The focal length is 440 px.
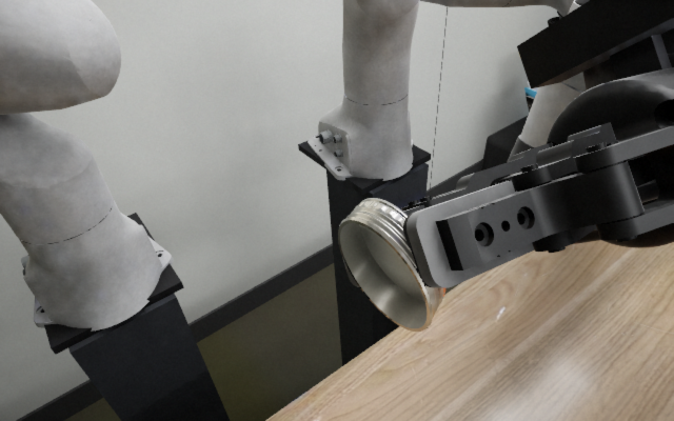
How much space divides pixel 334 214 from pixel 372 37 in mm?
399

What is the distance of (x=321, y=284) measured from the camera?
5.798 feet

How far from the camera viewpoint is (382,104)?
0.72 m

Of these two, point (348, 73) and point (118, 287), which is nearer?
point (118, 287)

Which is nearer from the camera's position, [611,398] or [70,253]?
[611,398]

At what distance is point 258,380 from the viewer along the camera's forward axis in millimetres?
1460

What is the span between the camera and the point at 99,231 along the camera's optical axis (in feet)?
1.72

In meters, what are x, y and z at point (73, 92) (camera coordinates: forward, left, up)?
(0.405, 0.241, 0.108)

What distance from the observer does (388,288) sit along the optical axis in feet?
0.51

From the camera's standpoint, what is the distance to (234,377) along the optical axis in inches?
58.03

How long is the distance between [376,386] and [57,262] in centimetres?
39.4

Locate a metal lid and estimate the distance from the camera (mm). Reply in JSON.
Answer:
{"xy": [381, 241], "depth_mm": 150}

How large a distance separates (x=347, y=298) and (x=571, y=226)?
3.192ft

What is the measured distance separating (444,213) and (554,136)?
0.12 metres

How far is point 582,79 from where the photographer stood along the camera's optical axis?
29.7cm

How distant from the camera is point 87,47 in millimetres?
391

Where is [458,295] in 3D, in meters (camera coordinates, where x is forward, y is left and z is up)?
(0.593, -0.163, -0.113)

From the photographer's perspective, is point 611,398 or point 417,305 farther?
point 611,398
